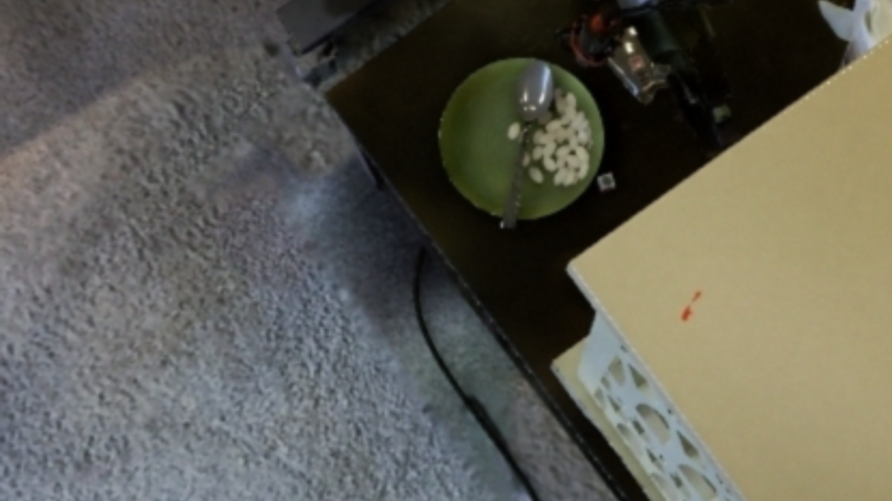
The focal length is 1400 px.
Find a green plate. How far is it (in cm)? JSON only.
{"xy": [478, 106], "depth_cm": 160.3}
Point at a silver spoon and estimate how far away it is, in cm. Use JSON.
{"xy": [538, 84], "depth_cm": 159.6}
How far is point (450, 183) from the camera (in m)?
1.593
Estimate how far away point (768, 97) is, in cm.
161.1
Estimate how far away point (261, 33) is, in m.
2.021
